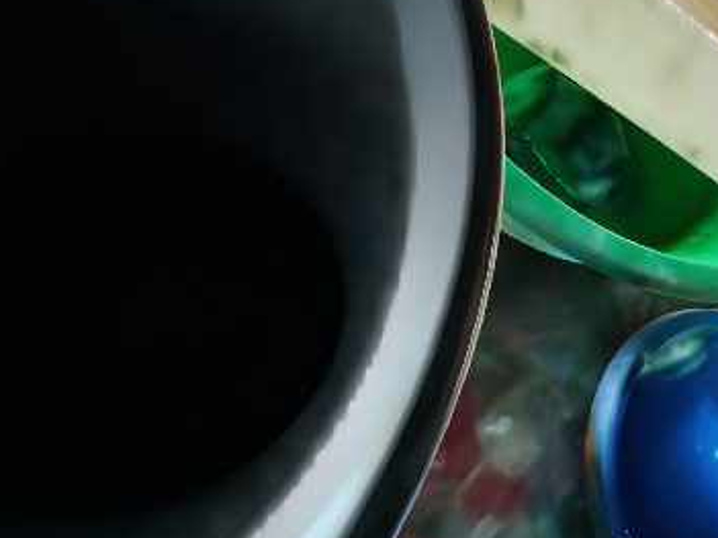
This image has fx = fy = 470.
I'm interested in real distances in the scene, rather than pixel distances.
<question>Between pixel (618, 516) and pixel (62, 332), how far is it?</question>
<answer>About 26.0 cm.</answer>
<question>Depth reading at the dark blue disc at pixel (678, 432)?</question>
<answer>About 24.2 cm.</answer>
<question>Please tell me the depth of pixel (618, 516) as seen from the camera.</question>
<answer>About 22.1 cm.</answer>
